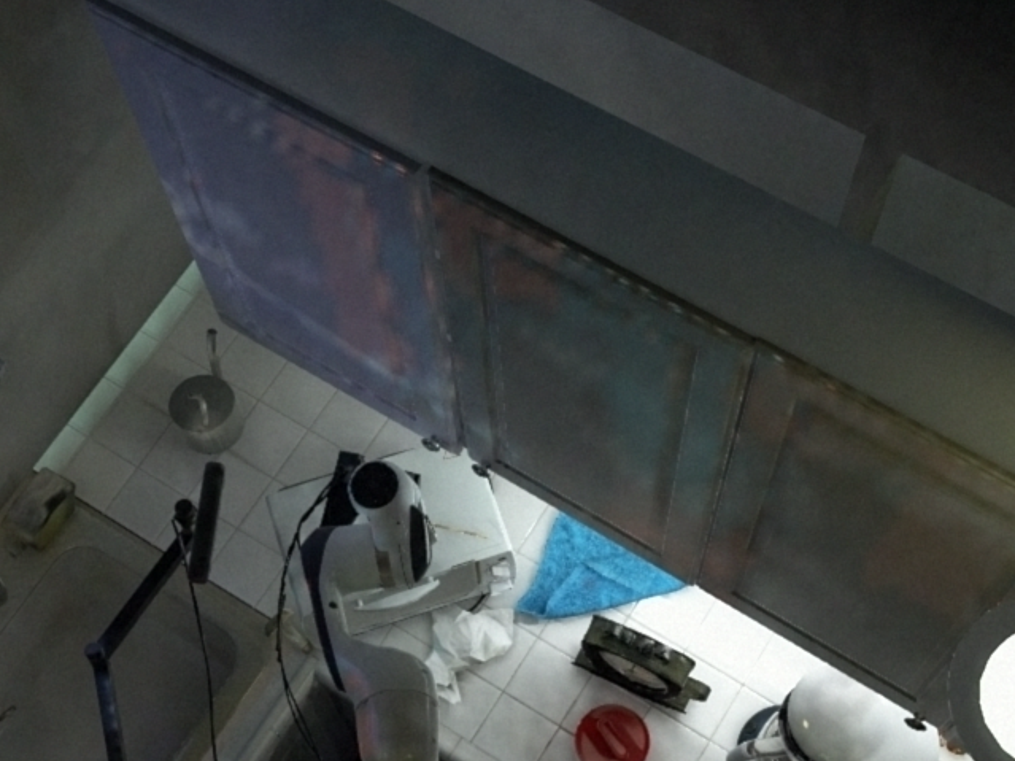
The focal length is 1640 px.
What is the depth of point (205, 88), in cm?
178.3
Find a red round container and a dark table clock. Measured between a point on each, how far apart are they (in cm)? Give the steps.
Red round container: at (617, 728), depth ≈ 266.0 cm
Dark table clock: at (661, 663), depth ≈ 256.3 cm
Offset across the image ≈ 13.1 cm
Depth offset = 266.0 - 256.3 = 9.7 cm
Straight-line distance = √(offset across the image² + depth offset²) = √(13.1² + 9.7²) = 16.3 cm
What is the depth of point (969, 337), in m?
1.369
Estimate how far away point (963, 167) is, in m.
1.688
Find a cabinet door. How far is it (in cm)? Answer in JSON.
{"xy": [899, 577], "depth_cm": 184.6}
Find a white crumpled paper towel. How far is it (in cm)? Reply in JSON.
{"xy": [458, 648], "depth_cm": 274.7}
